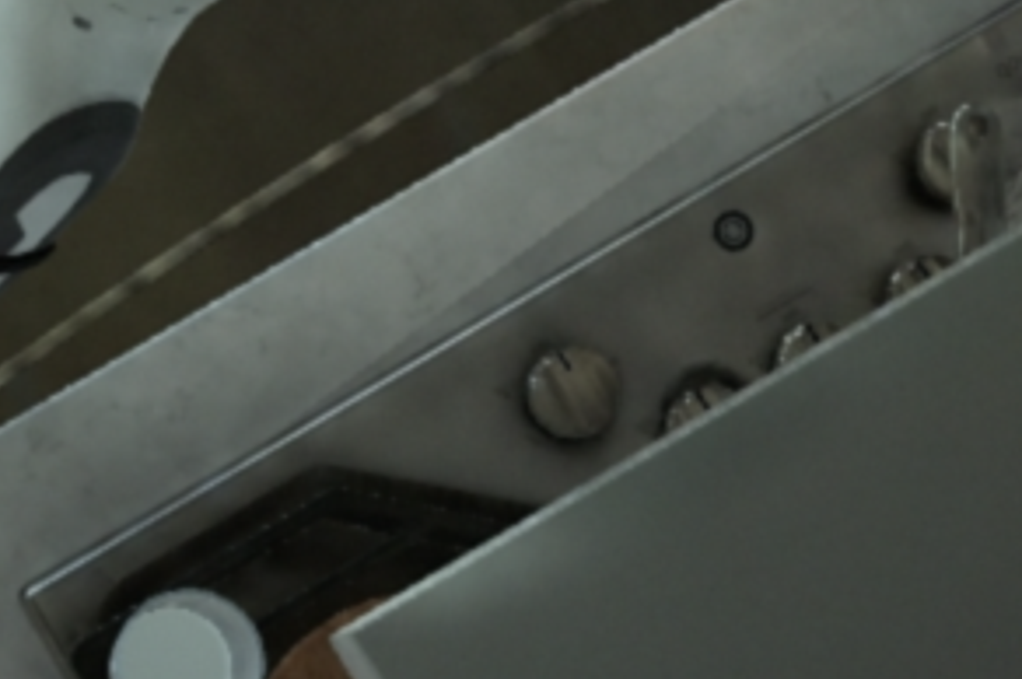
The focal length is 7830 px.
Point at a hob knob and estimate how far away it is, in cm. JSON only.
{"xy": [565, 386], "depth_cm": 364.9}
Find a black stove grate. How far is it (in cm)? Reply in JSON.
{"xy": [397, 519], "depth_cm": 363.1}
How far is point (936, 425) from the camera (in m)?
2.850
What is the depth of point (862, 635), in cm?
281.6
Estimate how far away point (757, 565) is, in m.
2.829
